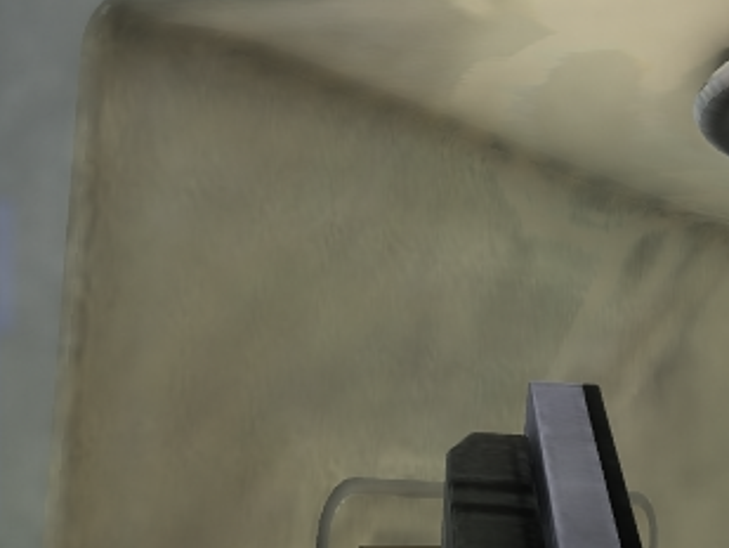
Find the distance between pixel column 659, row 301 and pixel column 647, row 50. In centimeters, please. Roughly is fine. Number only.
14
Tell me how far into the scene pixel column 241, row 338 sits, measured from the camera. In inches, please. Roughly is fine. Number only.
10
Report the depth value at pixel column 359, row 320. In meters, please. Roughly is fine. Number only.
0.27
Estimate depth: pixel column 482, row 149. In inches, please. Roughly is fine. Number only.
12
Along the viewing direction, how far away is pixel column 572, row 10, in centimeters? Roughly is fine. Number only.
22
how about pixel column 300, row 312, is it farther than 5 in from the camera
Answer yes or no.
yes
